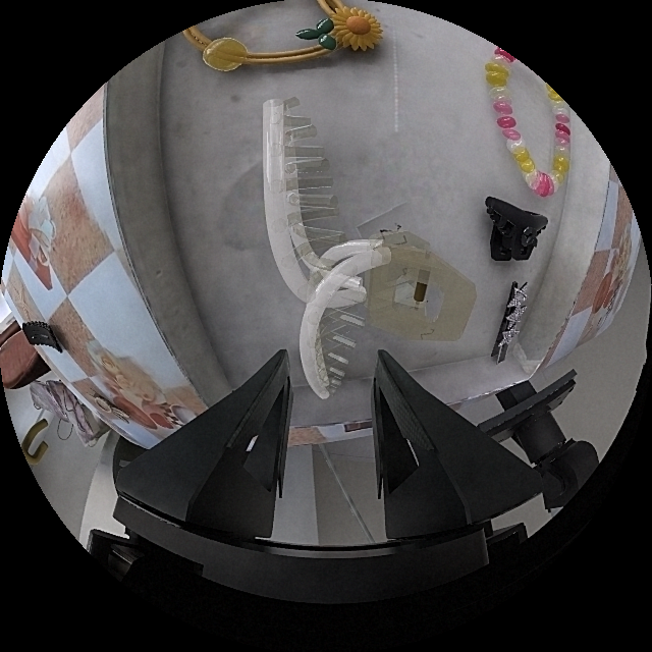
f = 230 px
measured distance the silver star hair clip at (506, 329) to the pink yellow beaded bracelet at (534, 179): 9.2 cm.
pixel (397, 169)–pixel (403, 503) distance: 10.9 cm.
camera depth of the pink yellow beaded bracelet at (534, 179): 5.4 cm.
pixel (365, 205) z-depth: 7.1 cm.
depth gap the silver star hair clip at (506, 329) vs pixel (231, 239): 4.0 cm.
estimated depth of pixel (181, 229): 6.7 cm.
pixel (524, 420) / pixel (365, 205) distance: 32.0 cm.
